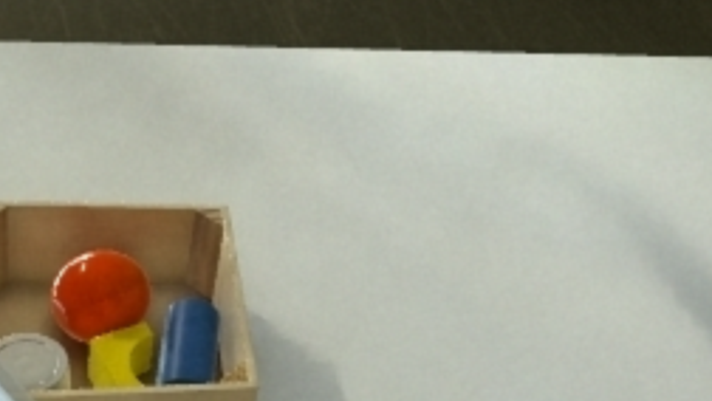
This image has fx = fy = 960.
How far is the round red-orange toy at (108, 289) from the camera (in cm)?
47.0
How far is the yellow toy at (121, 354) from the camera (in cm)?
50.4
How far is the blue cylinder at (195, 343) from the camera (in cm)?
49.7
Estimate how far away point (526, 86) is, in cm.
87.0
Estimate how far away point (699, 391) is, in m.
0.62
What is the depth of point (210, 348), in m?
0.50
